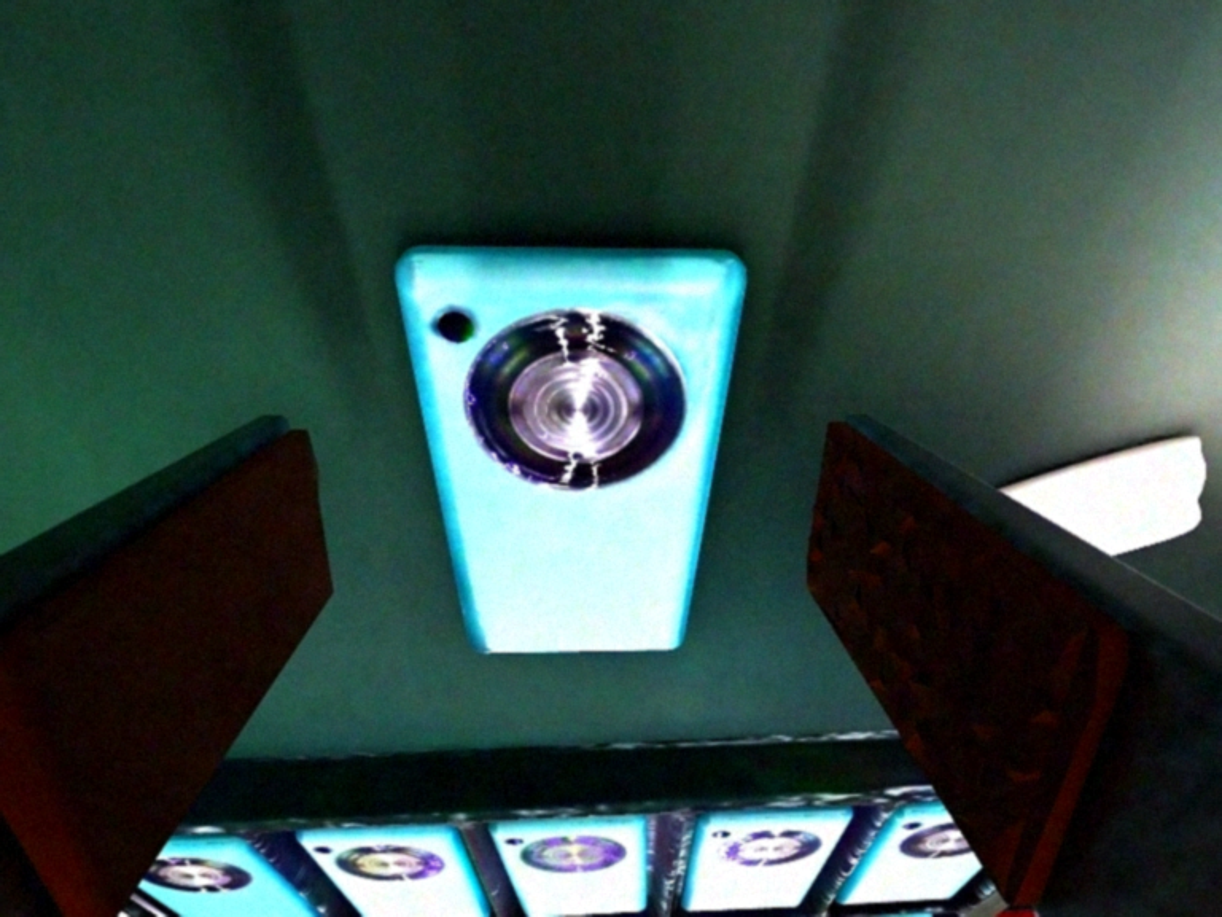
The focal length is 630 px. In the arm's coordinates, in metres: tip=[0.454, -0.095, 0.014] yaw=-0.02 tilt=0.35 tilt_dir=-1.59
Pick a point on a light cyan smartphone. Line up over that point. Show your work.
Light cyan smartphone: pixel (578, 508)
Going straight down, the gripper lands at: (573, 389)
Error right in the image ≈ 0.001 m
Error up in the image ≈ -0.030 m
Image right, in the arm's axes = (cos(yaw), sin(yaw)) = (cos(-0.02), sin(-0.02)) = (1.000, -0.020)
Image up, in the arm's axes = (-sin(yaw), cos(yaw)) = (0.020, 1.000)
Move = error right × image right + error up × image up = 0.001 × (1.000, -0.020) + (-0.030) × (0.020, 1.000) = (0.000, -0.030) m
Target = tip + move = (0.454, -0.095) + (0.000, -0.030) = (0.454, -0.125) m
Distance to move = √(0.000² + (-0.030)²) = 0.030 m
Already lined up (within 0.02 m)? 0.030 ≥ 0.02, so no
